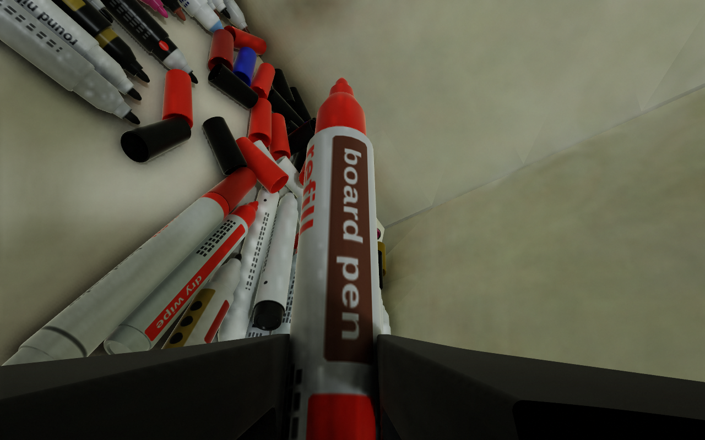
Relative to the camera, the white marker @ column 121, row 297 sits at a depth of 5.6 inches.
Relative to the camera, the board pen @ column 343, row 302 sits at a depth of 2.5 inches.
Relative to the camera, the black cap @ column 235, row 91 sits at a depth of 10.7 inches.
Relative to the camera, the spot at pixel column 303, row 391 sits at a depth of 2.3 inches.
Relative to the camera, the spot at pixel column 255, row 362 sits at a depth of 1.8 inches.
